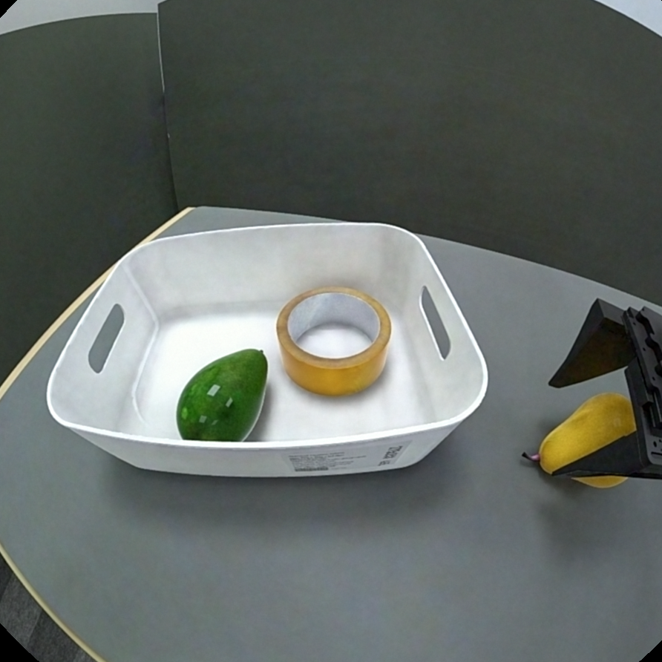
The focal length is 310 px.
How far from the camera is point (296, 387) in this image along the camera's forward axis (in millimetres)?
258

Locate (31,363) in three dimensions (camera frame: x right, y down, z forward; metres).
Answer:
(-0.377, 0.045, 0.265)

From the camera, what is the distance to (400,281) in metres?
0.295

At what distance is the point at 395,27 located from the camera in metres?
0.360

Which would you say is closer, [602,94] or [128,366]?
[128,366]

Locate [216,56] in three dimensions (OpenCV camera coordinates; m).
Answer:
(-0.260, -0.603, 0.469)

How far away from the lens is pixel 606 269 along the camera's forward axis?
1.698 ft

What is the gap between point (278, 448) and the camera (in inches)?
5.17

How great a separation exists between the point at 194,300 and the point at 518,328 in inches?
14.11

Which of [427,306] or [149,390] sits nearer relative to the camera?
[149,390]

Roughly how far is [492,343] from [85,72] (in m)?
0.934

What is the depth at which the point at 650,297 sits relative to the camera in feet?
1.634

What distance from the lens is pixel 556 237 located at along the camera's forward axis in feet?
1.741

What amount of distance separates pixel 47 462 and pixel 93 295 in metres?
0.250

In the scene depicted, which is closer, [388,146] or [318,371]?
[318,371]

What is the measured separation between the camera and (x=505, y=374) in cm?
26.7

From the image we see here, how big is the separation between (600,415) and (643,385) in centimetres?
7.5
